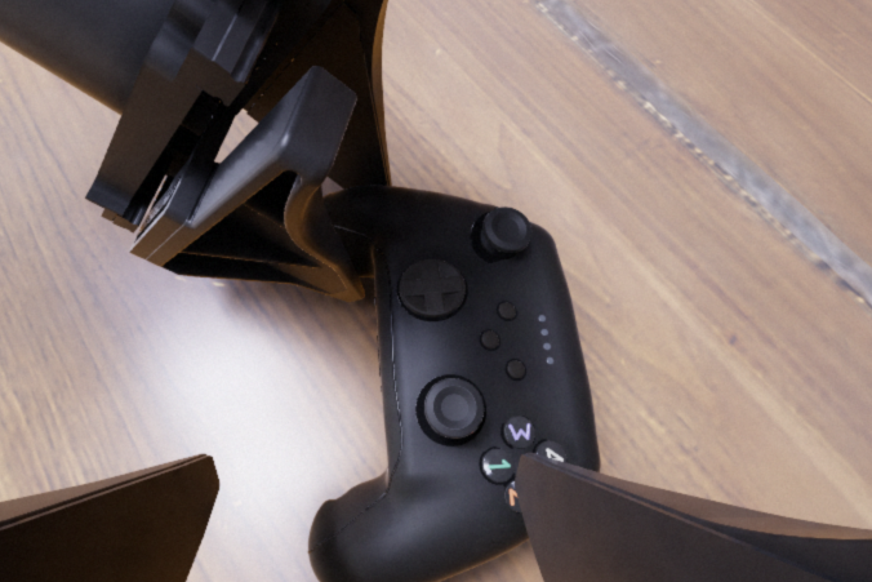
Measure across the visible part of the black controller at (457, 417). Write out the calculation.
Real span ~ 13.1 cm
Opposite edges: (451, 576), (467, 198)
Span in pixels = sqrt((467 - 451)**2 + (576 - 198)**2) = 378 px
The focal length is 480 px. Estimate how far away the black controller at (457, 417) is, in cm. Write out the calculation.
Depth = focal length * real span / span in pixels = 480 * 13.1 / 378 = 16.6 cm
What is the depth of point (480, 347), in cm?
15.8
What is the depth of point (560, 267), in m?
0.176
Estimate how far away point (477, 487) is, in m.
0.148
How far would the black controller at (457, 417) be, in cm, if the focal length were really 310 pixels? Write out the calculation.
Depth = focal length * real span / span in pixels = 310 * 13.1 / 378 = 10.7 cm
